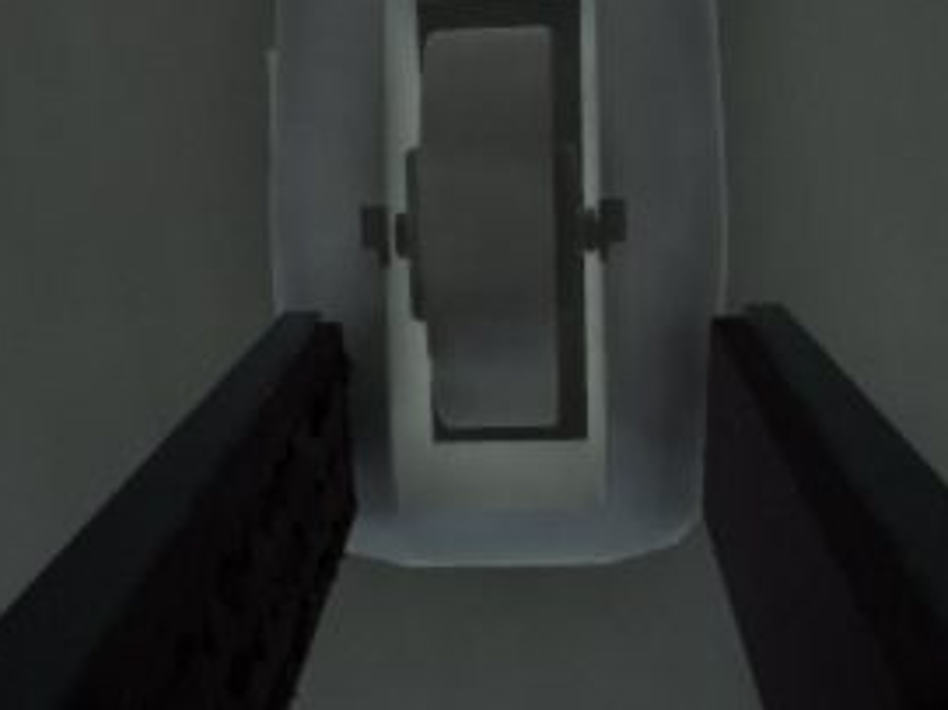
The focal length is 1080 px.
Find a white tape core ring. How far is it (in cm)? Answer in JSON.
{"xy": [501, 271], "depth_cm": 9.5}
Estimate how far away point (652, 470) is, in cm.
10.8
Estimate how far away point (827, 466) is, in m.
0.06
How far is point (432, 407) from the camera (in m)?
0.14
